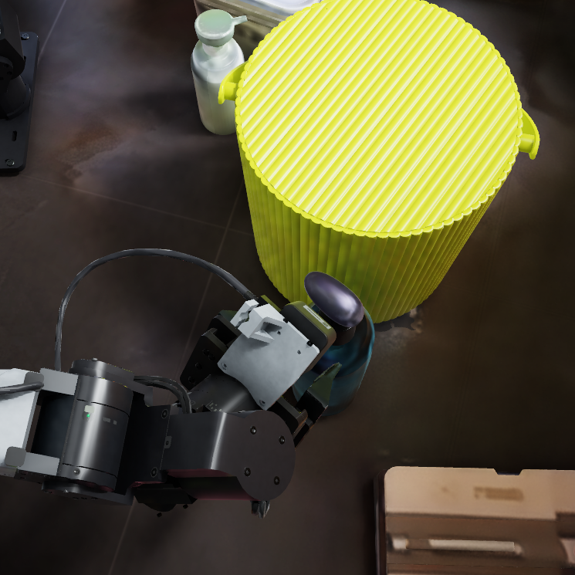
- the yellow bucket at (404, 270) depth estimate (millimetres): 799
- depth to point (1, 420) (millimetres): 520
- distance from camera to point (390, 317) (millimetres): 951
